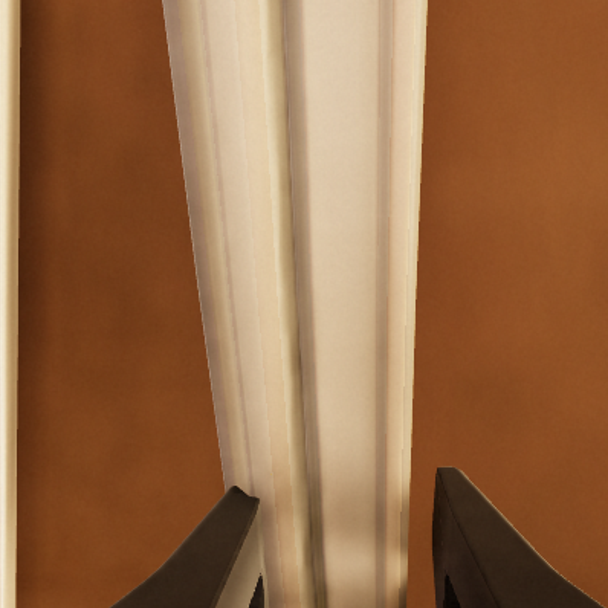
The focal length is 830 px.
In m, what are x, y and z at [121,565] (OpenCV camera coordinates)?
(-0.044, 0.064, 0.201)

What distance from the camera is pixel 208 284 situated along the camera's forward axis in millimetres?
91

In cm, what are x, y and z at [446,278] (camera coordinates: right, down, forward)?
(2.8, -0.5, 16.1)

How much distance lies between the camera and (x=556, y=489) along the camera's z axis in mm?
185

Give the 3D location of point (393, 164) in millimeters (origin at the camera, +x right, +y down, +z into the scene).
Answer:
(8, -13, 77)

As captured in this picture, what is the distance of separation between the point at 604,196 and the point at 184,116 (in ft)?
0.32

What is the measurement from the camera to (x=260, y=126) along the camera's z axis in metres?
0.08

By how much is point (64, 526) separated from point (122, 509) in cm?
1.5

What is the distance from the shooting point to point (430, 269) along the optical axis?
16.0cm

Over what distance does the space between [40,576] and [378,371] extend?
0.485 feet

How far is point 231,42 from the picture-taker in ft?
0.24

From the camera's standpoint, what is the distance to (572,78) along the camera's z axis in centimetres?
14.2

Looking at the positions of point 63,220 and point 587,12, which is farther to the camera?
point 63,220

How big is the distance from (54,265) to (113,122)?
32mm

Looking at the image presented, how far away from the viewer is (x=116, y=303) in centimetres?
16.7

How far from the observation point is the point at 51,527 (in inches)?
7.71

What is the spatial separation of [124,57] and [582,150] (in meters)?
0.08

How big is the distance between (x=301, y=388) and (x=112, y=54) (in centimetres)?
7.9

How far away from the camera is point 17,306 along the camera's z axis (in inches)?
6.50

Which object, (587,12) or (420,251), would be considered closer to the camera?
(587,12)
